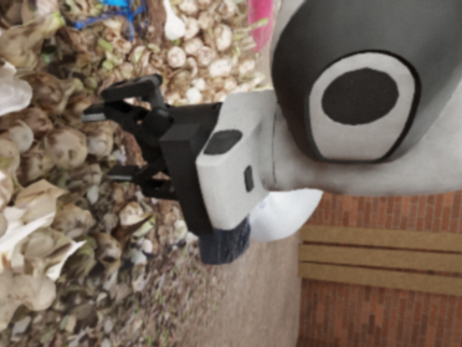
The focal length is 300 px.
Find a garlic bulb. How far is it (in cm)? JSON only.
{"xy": [60, 141], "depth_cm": 36.6}
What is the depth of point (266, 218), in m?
1.061
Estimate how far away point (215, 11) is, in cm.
75.5
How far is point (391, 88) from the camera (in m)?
0.135
